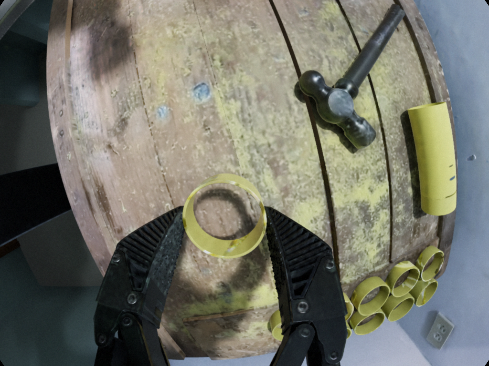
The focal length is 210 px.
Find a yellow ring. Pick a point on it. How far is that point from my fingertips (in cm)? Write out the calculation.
Where the fingertips would meet: pixel (225, 205), depth ≈ 14.0 cm
Yellow ring: pixel (254, 235), depth ≈ 13.4 cm
Ahead = object depth - fingertip depth = 13.4 - 14.0 = -0.6 cm
Right of the fingertips ≈ 1.9 cm
Down from the fingertips ≈ 1.9 cm
Straight-line distance = √(ahead² + right² + down²) = √((-0.6)² + 1.9² + 1.9²) = 2.8 cm
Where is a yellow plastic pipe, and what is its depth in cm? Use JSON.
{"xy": [437, 152], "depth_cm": 15.1}
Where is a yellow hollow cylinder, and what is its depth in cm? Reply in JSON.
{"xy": [428, 206], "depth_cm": 17.8}
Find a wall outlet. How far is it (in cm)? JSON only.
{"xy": [438, 317], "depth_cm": 27.7}
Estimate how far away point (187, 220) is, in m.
0.127
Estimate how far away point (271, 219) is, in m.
0.115
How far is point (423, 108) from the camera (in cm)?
14.8
